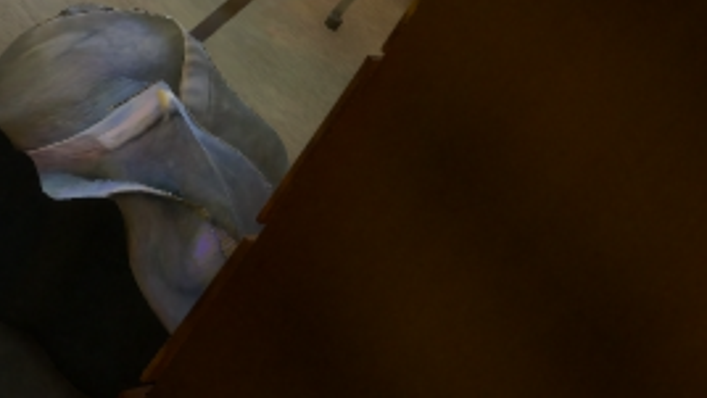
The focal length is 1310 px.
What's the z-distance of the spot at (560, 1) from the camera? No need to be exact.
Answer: around 26 inches
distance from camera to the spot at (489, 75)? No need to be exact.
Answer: around 27 inches
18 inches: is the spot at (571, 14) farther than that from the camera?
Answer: yes
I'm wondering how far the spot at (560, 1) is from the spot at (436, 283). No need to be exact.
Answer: around 7 inches
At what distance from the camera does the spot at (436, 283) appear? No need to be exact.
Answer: around 29 inches
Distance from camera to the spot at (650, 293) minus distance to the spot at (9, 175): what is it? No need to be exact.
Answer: around -15 inches
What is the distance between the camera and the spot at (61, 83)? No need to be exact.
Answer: around 41 inches
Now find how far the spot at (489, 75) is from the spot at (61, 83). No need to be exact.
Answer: around 19 inches
